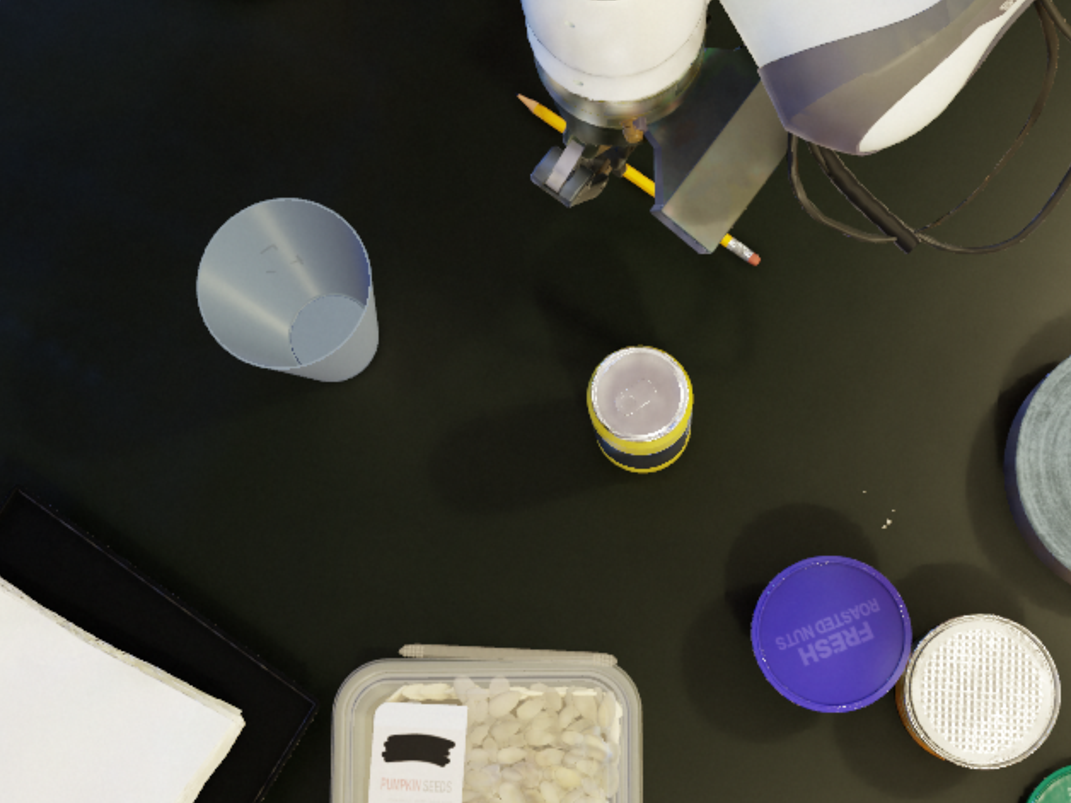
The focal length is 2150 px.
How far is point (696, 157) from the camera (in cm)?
107.8
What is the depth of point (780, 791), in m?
1.26
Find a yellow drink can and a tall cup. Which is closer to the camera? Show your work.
Yellow drink can: at (654, 384), depth ≈ 116.9 cm
Tall cup: at (309, 309), depth ≈ 132.0 cm
Depths: 116.9 < 132.0
Answer: yellow drink can
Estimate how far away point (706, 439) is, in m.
1.31
